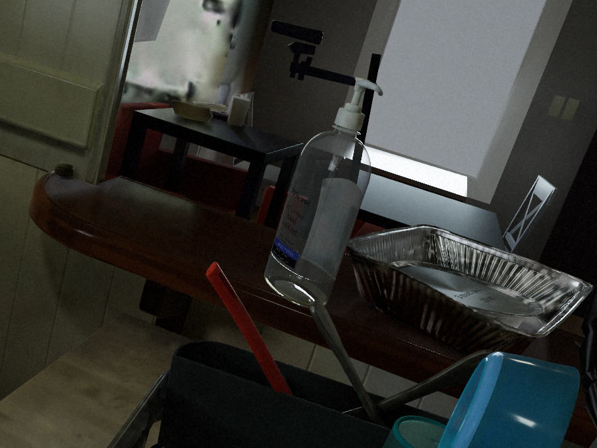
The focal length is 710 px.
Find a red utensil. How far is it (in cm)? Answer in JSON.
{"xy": [231, 303], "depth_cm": 60.8}
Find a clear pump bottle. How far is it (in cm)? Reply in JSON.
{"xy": [308, 201], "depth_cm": 81.5}
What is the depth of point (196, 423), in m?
0.670
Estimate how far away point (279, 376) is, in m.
0.638
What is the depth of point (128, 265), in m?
0.896
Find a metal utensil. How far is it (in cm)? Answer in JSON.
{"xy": [335, 342], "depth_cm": 64.3}
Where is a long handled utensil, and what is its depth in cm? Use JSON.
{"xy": [447, 378], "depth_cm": 63.6}
